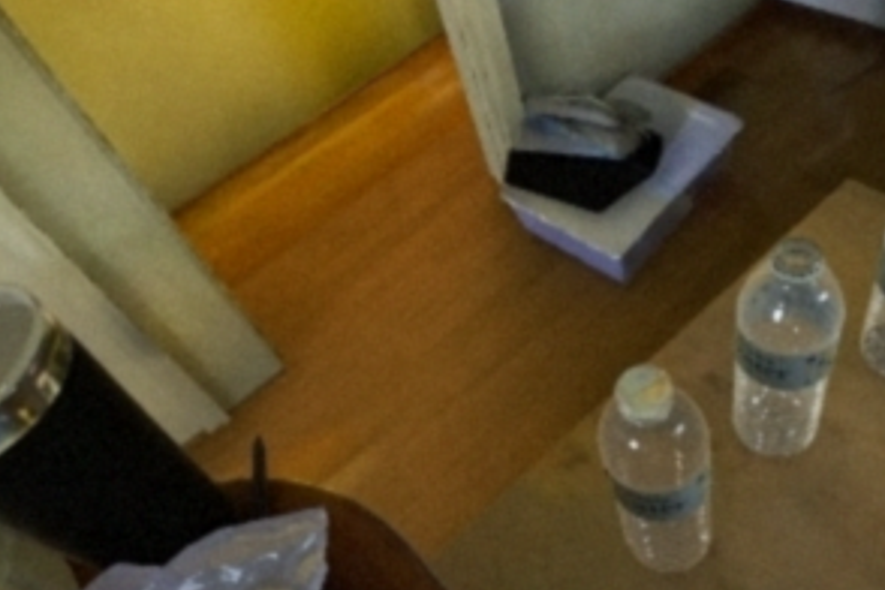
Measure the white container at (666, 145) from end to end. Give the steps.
Real size: about 51.1 cm
Edge pixels: (522, 120), (695, 206)
Size in pixels = sqrt((695 - 522)^2 + (206 - 120)^2) = 193 px
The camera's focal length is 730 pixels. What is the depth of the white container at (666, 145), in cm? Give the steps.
Distance from the camera = focal length * real size / size in pixels = 730 * 51.1 / 193 = 193.3 cm
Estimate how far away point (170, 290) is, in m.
1.59
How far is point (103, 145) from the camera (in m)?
1.35
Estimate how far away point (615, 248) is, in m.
1.70
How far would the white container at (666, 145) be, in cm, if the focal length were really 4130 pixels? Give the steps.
Distance from the camera = focal length * real size / size in pixels = 4130 * 51.1 / 193 = 1093.5 cm
